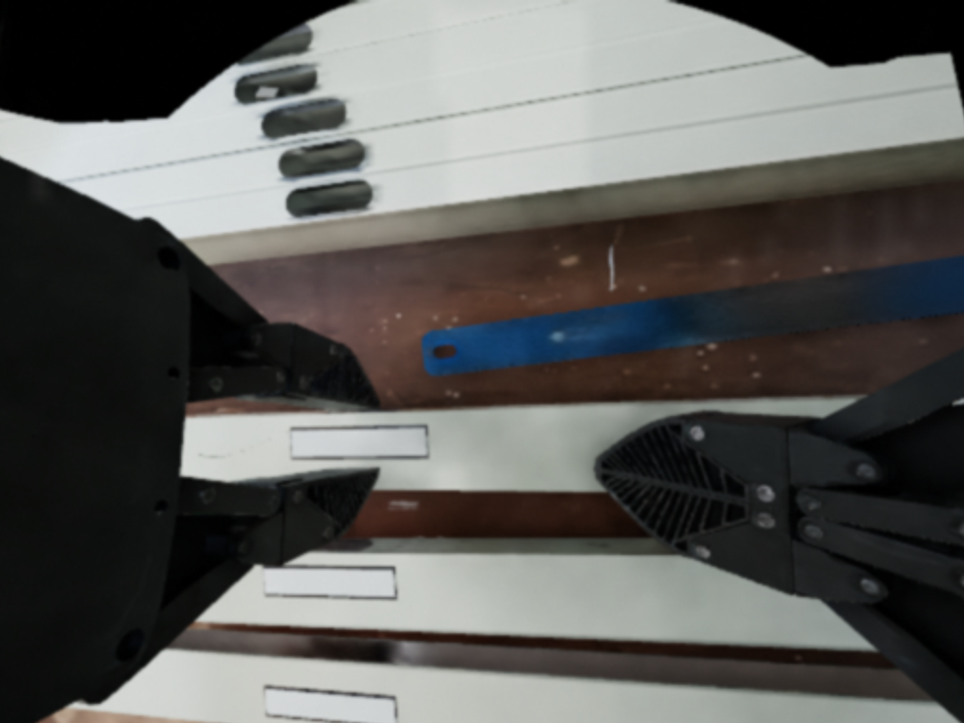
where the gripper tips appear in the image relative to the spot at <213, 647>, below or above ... above
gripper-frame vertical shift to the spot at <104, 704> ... down by 6.2 inches
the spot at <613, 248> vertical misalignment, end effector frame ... up by 3.7 inches
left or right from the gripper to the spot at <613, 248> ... right
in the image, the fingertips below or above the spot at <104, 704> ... above
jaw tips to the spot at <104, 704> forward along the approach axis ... 1.2 inches
